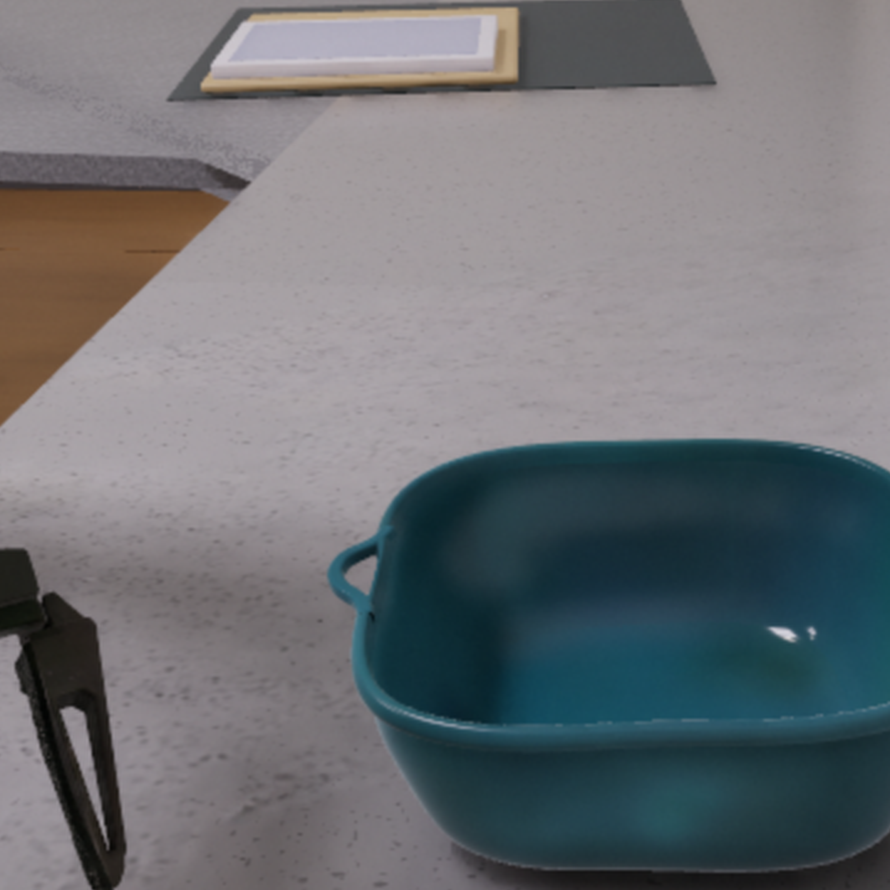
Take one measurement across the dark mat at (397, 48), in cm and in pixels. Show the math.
Physical size ≈ 52.1 cm
Opposite edges: (201, 54), (698, 40)
Size in the image = √((698 - 201)² + (54 - 40)²) = 497 px
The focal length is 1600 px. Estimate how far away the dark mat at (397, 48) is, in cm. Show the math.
Depth = focal length × physical size / size in the image = 1600 × 52.1 / 497 = 167.7 cm
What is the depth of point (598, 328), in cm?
99.4
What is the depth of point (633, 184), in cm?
125.6
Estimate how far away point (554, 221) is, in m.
1.178
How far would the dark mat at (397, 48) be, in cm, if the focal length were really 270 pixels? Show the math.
Depth = focal length × physical size / size in the image = 270 × 52.1 / 497 = 28.3 cm
